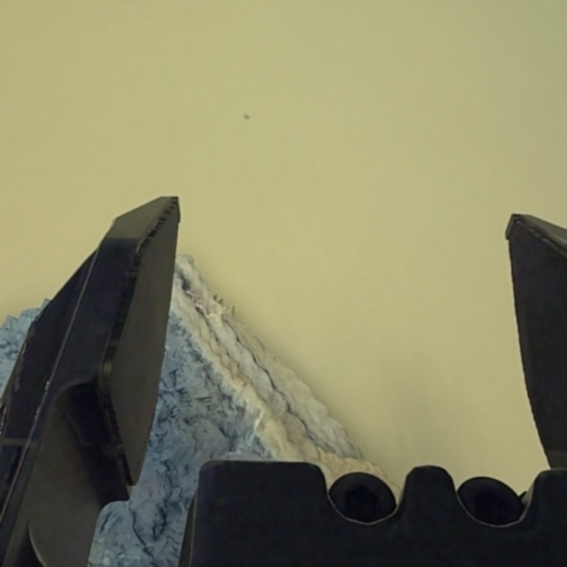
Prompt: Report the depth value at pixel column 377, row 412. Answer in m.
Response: Somewhere near 0.224 m.

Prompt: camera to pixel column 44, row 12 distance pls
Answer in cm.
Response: Maybe 24.5 cm.

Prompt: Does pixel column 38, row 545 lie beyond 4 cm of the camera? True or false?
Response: True.

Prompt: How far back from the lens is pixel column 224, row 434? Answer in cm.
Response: Around 17.3 cm.

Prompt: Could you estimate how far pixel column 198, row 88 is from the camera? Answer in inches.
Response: Roughly 10.1 in from the viewpoint.

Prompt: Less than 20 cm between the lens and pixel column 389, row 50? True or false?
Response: False.

